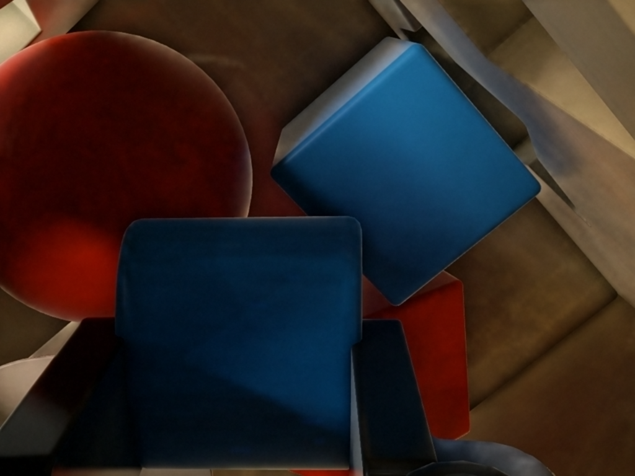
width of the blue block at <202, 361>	0.028 meters
